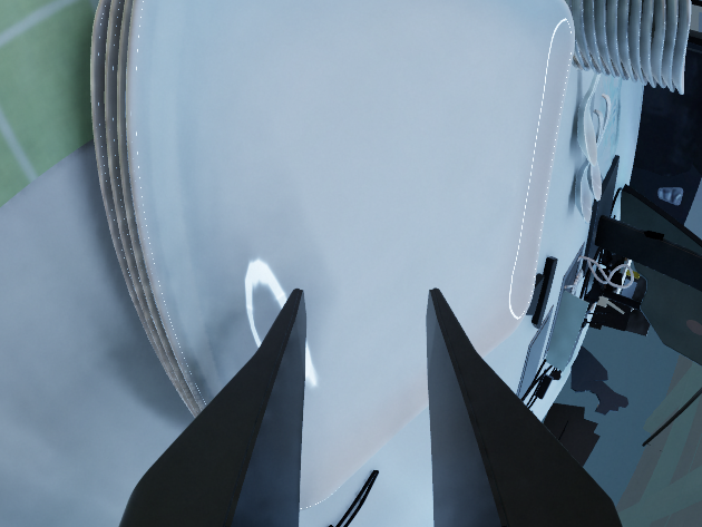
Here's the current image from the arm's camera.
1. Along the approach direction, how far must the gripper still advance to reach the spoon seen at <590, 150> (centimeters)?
That'd be 31.9 centimeters.
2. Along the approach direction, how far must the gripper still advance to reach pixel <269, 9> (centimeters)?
That'd be 1.0 centimeters.
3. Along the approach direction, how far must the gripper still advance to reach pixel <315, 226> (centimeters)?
That'd be 2.1 centimeters.
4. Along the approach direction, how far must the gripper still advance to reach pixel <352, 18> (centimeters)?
That'd be 3.2 centimeters.
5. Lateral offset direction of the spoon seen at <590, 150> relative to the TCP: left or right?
I'm going with right.
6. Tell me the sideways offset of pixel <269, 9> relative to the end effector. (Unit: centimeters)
About 2.4 centimeters left.
